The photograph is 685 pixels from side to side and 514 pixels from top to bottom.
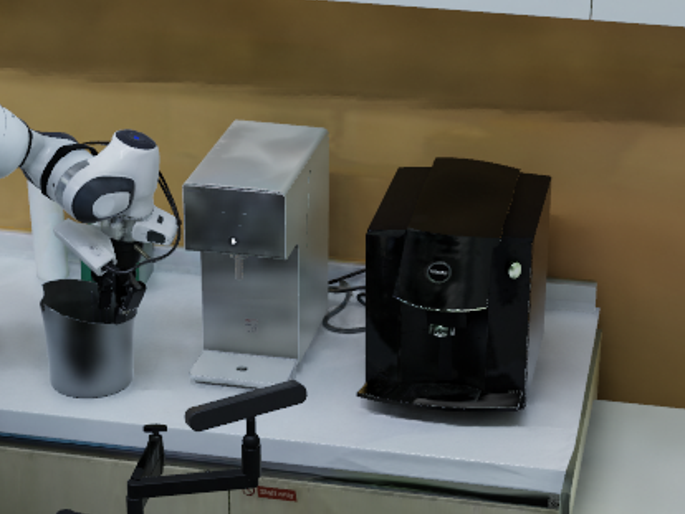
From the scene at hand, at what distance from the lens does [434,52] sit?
3.42 m

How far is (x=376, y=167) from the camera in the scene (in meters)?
3.54

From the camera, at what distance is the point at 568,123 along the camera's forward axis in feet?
11.21

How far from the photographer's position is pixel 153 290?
361.8 centimetres

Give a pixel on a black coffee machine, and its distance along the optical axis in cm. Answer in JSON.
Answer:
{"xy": [424, 286], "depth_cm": 307.1}

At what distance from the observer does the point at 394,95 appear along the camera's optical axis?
11.380 feet

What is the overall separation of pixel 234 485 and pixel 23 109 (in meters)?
1.26

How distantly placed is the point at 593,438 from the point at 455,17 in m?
0.82

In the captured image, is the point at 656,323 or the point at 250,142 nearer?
the point at 250,142

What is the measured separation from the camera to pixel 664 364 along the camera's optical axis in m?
3.58

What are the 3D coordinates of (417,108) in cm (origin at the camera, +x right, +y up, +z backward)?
(14.2, 28.2, -346.9)

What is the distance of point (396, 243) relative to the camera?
10.084ft

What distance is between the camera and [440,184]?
10.600ft

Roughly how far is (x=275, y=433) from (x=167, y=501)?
24.7cm

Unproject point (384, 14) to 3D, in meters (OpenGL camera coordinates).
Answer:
(0.078, 0.451, -3.407)

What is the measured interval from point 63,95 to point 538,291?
103.6 centimetres

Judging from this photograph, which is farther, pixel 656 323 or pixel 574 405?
pixel 656 323

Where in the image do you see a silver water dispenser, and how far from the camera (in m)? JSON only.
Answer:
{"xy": [267, 298], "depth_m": 3.270}
